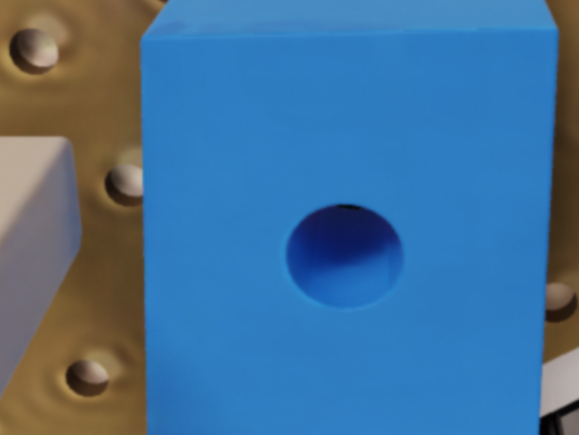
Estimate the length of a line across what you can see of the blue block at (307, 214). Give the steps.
Actual size ≈ 5.2 cm
Edges: (143, 217), (550, 210)
Size in the image = √((550 − 143)² + (217 − 210)²) = 407 px
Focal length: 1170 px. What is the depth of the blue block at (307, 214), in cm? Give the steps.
Distance = focal length × actual size / size in the image = 1170 × 5.2 / 407 = 14.9 cm
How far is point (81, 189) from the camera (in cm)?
18.5
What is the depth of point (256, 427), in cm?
16.3
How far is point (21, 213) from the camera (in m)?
0.14
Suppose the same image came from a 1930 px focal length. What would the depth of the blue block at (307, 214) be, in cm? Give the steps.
Distance = focal length × actual size / size in the image = 1930 × 5.2 / 407 = 24.7 cm
